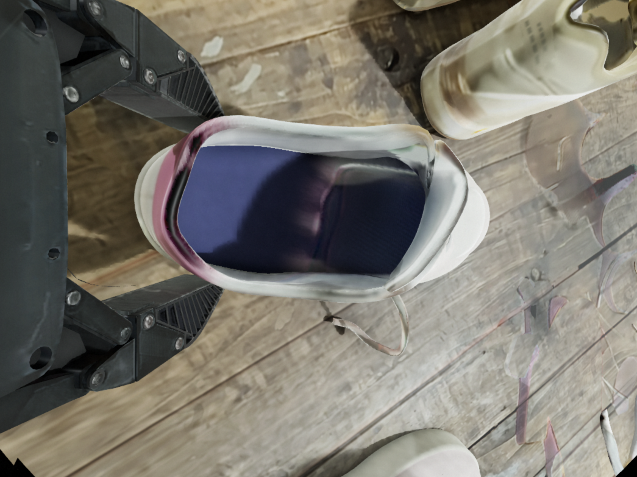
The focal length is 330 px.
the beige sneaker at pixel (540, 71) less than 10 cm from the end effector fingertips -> No
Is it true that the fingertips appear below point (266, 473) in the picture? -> No
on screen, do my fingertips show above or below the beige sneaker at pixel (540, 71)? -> Below
